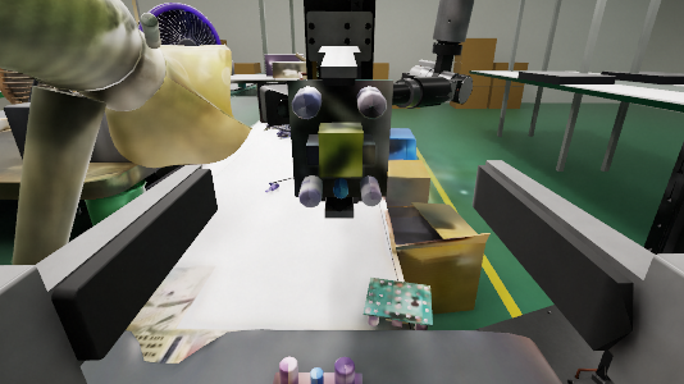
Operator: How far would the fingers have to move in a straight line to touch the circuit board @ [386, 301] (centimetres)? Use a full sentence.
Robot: The gap from the gripper tips to the circuit board @ [386, 301] is around 20.2 cm.
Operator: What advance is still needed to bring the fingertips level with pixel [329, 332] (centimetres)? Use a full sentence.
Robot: Along the tool axis, pixel [329, 332] sits beyond the tool tip by 5.6 cm.
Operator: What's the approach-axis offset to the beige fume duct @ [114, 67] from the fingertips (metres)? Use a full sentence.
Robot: Counting only the direction the gripper points, the beige fume duct @ [114, 67] is ahead of the jaw tips by 0.149 m.
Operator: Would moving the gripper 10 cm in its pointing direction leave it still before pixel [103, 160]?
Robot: Yes
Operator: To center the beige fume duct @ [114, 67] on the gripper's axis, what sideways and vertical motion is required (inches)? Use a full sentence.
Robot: To line the gripper up with the beige fume duct @ [114, 67] in its own frame, it should move 6.2 in left and 0.9 in up.
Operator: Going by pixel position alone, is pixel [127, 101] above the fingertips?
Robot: Yes.
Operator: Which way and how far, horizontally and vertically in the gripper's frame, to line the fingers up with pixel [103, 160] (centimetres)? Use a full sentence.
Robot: To center pixel [103, 160] on the tool axis, the gripper moves 30.0 cm left and 9.6 cm down.
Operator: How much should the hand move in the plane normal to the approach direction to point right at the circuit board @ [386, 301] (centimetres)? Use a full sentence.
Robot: To line the gripper up with the circuit board @ [386, 301] in its own frame, it should move 3.5 cm right and 15.7 cm down.
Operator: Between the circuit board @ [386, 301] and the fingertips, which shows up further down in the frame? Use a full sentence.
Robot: The circuit board @ [386, 301] is further down in the frame.
